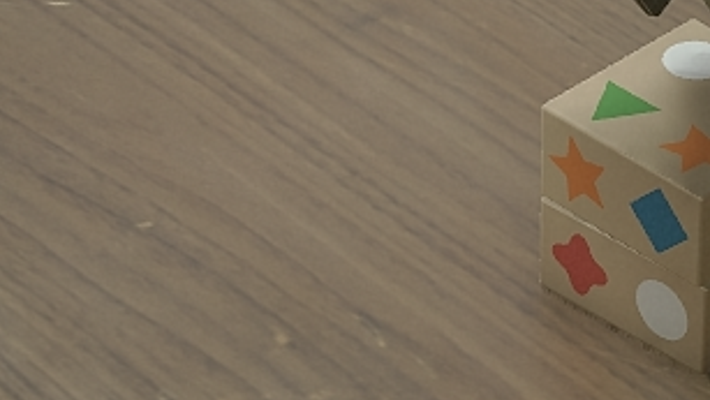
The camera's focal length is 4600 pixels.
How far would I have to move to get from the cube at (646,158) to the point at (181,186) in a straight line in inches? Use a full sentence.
The actual distance between the cube at (646,158) and the point at (181,186) is close to 5.1 inches.
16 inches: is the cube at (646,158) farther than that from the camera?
yes
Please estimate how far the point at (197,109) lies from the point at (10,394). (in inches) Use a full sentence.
The Euclidean distance from the point at (197,109) to the point at (10,394) measures 4.4 inches.
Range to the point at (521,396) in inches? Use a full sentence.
The z-distance from the camera to the point at (521,396) is 39.4 inches.
